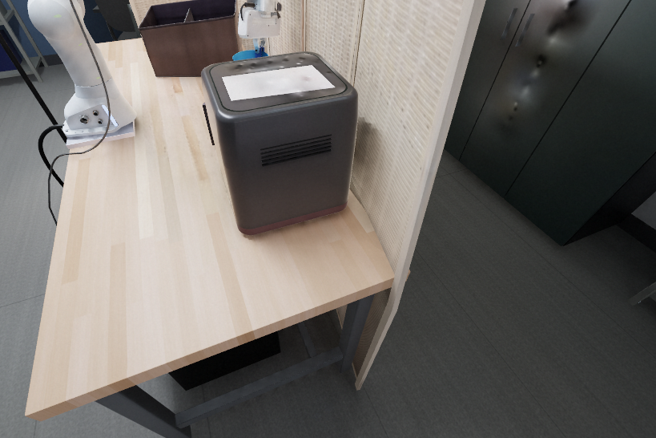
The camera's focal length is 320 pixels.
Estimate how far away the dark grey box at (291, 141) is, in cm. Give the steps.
Physical size ~ 39.0 cm
Endpoints: (271, 55), (309, 219)
Size in the image = sqrt((309 - 271)**2 + (219 - 55)**2) = 168 px
Depth = focal length * physical size / size in the image = 320 * 39.0 / 168 = 74.3 cm
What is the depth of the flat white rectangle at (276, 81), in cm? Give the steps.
Physical size ~ 20.0 cm
Endpoints: (226, 88), (323, 76)
Size in the image = sqrt((323 - 226)**2 + (88 - 76)**2) = 98 px
Depth = focal length * physical size / size in the image = 320 * 20.0 / 98 = 65.3 cm
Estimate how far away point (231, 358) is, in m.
1.19
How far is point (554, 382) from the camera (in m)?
1.27
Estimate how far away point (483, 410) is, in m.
1.21
